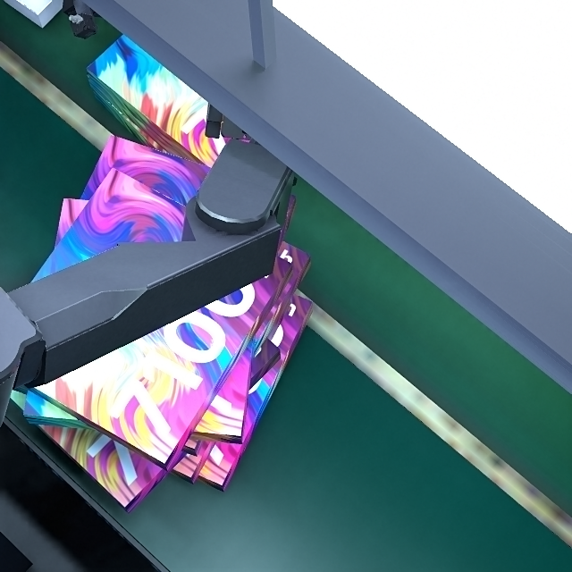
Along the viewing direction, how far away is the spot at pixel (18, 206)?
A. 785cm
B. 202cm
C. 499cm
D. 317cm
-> B.
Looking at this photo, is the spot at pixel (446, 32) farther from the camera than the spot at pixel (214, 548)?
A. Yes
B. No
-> B.
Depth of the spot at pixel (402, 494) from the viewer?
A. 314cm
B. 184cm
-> B.
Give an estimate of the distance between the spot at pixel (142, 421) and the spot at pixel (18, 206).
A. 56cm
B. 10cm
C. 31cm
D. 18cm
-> A.
